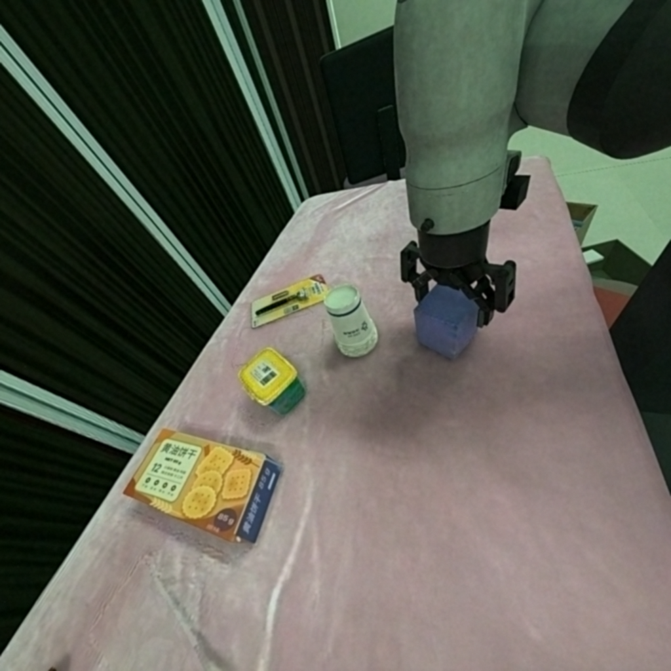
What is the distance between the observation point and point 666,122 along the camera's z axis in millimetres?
151

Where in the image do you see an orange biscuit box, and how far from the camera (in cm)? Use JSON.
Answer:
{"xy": [189, 470], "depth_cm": 37.3}

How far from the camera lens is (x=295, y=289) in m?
0.65

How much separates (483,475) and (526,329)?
9.00 inches

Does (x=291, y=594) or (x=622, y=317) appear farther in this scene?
(x=622, y=317)

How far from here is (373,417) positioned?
0.40 m

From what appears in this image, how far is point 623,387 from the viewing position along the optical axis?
0.33m

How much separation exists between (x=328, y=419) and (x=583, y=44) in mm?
423

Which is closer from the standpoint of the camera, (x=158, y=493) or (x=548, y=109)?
(x=548, y=109)

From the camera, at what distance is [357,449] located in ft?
1.24

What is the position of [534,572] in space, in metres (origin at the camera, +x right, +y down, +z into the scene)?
(0.187, 0.223, 0.259)

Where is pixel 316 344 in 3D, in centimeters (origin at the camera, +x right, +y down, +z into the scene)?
(-3.7, 1.7, 52.3)

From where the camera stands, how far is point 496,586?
0.853 ft

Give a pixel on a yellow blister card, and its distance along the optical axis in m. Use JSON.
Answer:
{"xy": [266, 310], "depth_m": 0.615}

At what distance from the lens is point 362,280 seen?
0.60 metres

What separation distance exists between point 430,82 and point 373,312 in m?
0.37

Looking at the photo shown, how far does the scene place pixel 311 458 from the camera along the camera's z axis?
389 millimetres

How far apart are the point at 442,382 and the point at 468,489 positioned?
0.14 m

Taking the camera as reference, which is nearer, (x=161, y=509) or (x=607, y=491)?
(x=607, y=491)

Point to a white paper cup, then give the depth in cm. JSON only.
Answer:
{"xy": [341, 316], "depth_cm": 41.3}
